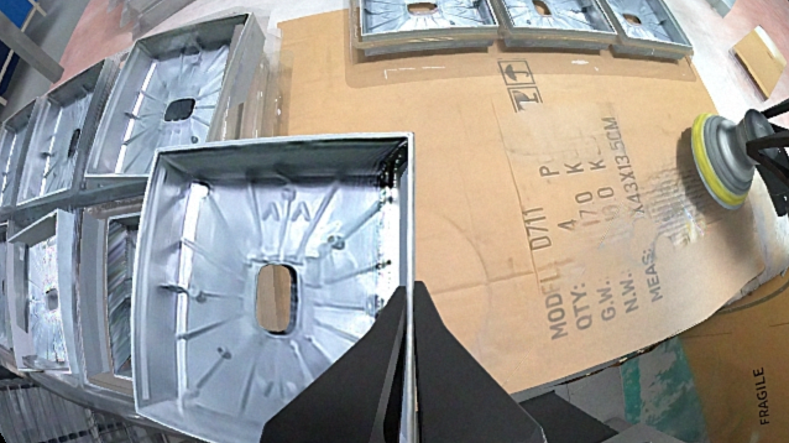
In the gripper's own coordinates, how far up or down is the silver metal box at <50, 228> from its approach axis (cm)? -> Move the gripper 1.2 centimeters down.
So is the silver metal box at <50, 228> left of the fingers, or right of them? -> My answer: left.
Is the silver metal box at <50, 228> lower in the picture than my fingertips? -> No.
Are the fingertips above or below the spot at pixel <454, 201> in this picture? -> The fingertips appear below the spot at pixel <454, 201> in the picture.
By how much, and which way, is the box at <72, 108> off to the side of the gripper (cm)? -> About 37.4 centimeters left, I think.
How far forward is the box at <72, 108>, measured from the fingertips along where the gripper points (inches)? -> Still 5.5 inches.
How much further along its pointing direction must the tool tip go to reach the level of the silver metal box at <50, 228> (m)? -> About 0.043 meters, forward only.
